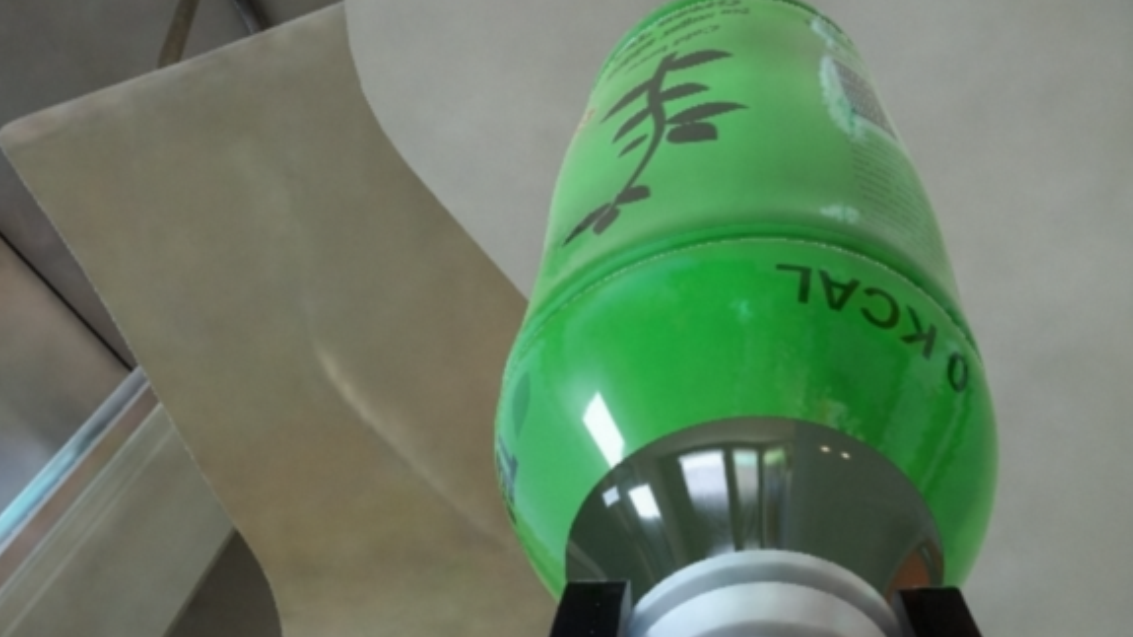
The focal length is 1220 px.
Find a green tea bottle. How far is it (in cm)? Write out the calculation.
Location: (761, 245)
Endpoints: (510, 524), (984, 374)
Apparent size = sqrt((984 - 510)^2 + (524 - 374)^2) = 497 px
Actual size ≈ 6.1 cm
Depth = focal length * actual size / apparent size = 1220 * 6.1 / 497 = 15.0 cm
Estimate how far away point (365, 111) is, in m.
0.628
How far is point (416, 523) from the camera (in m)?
0.759
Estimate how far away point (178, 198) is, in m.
0.657
